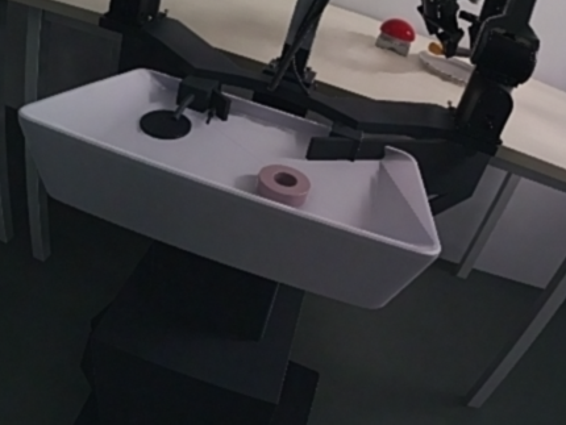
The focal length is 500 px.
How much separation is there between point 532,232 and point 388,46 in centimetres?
96.7

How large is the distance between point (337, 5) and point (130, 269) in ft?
3.226

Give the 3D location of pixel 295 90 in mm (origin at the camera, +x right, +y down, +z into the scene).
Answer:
(16, -174, 696)

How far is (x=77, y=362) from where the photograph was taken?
1099mm

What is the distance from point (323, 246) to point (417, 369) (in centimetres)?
104.2

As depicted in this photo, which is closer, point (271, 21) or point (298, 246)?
point (298, 246)

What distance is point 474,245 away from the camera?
1630mm

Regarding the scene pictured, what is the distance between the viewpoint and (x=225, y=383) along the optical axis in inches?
23.93

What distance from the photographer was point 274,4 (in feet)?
3.975

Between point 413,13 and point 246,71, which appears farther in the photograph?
point 413,13

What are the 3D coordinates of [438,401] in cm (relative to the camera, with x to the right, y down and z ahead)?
(40.7, 52.5, 124.2)

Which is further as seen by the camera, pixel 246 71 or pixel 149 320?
pixel 246 71

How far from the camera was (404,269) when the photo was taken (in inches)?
16.95

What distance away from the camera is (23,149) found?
5.555 feet

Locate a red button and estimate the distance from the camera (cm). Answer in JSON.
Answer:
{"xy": [400, 32], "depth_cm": 107.9}

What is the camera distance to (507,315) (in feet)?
5.228

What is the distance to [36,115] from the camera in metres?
0.456

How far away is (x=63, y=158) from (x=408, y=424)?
1.067 meters
